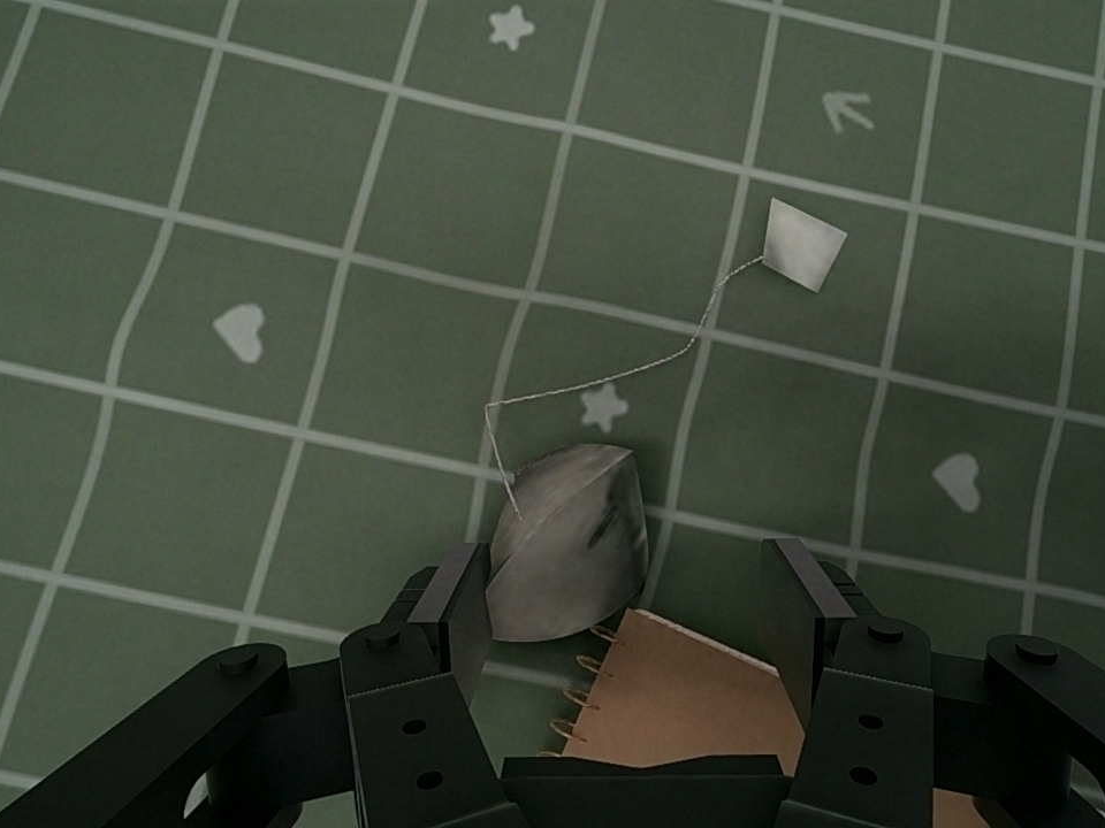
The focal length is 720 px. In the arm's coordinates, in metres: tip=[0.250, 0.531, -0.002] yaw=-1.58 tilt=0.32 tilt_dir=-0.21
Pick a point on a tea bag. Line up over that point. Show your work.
Tea bag: pixel (577, 531)
Where the gripper would land: (618, 577)
Error right in the image ≈ -0.010 m
Error up in the image ≈ 0.012 m
Image right, in the arm's axes = (cos(yaw), sin(yaw)) = (cos(-1.58), sin(-1.58)) = (-0.009, -1.000)
Image up, in the arm's axes = (-sin(yaw), cos(yaw)) = (1.000, -0.009)
Move = error right * image right + error up * image up = -0.010 * (-0.009, -1.000) + 0.012 * (1.000, -0.009) = (0.012, 0.010) m
Goal = tip + move = (0.250, 0.531) + (0.012, 0.010) = (0.262, 0.541) m
Length of the move = sqrt(0.012^2 + 0.010^2) = 0.016 m
Already lined up (within 0.02 m)? 0.016 < 0.02, so yes
